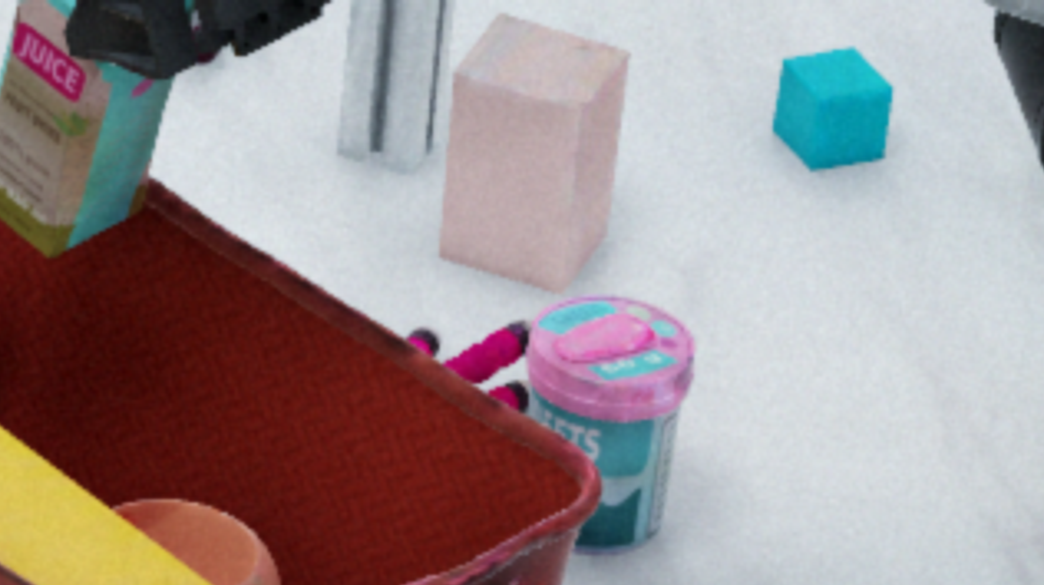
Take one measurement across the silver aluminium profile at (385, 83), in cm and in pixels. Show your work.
True span ≈ 4.9 cm
Endpoints: (344, 79), (445, 89)
Span in the image = sqrt((445 - 344)^2 + (89 - 79)^2) = 101 px
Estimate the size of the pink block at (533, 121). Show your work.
True span ≈ 11.6 cm
Endpoints: (514, 280), (546, 26)
Span in the image = sqrt((546 - 514)^2 + (280 - 26)^2) = 256 px
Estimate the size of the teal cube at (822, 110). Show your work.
True span ≈ 5.8 cm
Endpoints: (773, 118), (891, 99)
Span in the image = sqrt((891 - 773)^2 + (118 - 99)^2) = 120 px
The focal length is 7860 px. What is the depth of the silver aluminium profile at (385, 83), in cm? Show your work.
Distance from the camera = focal length * true span / span in the image = 7860 * 4.9 / 101 = 381.3 cm
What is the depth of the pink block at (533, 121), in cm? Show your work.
Distance from the camera = focal length * true span / span in the image = 7860 * 11.6 / 256 = 356.2 cm
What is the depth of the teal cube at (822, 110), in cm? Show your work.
Distance from the camera = focal length * true span / span in the image = 7860 * 5.8 / 120 = 379.9 cm
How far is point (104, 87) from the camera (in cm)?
318.6
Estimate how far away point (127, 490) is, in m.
3.36
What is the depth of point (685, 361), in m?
3.37
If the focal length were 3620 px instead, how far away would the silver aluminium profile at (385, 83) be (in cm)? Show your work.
Distance from the camera = focal length * true span / span in the image = 3620 * 4.9 / 101 = 175.6 cm
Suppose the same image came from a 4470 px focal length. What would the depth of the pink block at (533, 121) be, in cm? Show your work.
Distance from the camera = focal length * true span / span in the image = 4470 * 11.6 / 256 = 202.5 cm
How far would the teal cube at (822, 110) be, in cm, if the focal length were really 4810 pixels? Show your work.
Distance from the camera = focal length * true span / span in the image = 4810 * 5.8 / 120 = 232.5 cm
